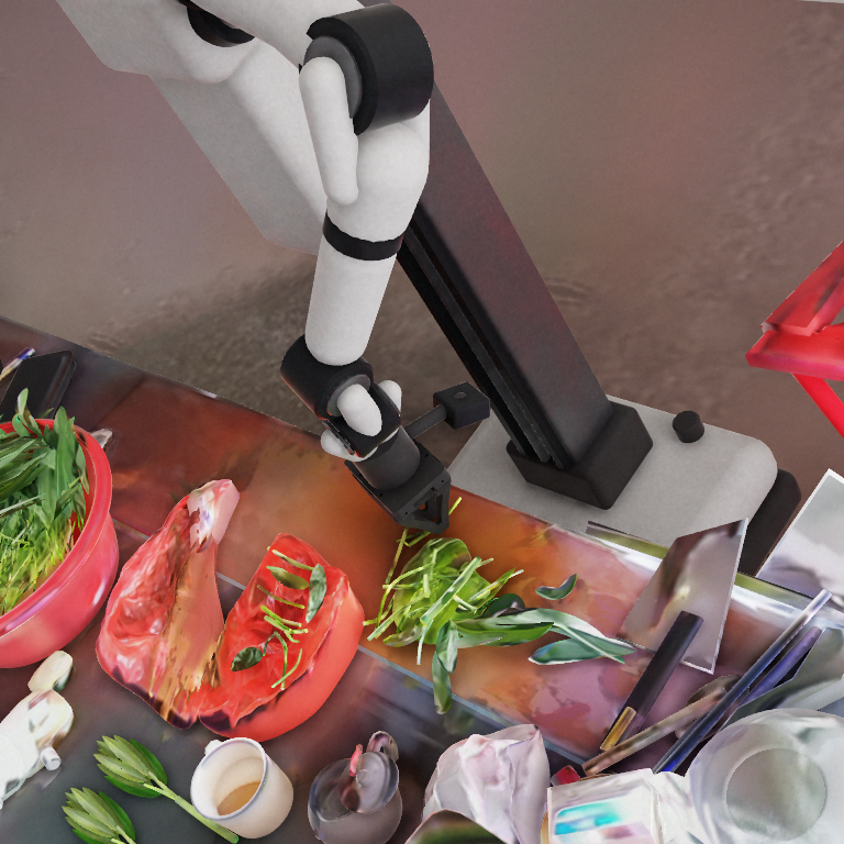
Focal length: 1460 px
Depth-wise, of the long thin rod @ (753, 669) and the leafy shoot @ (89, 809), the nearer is the long thin rod.
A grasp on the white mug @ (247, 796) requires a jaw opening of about 0.09 metres.
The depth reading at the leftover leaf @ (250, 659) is 1.41 metres.
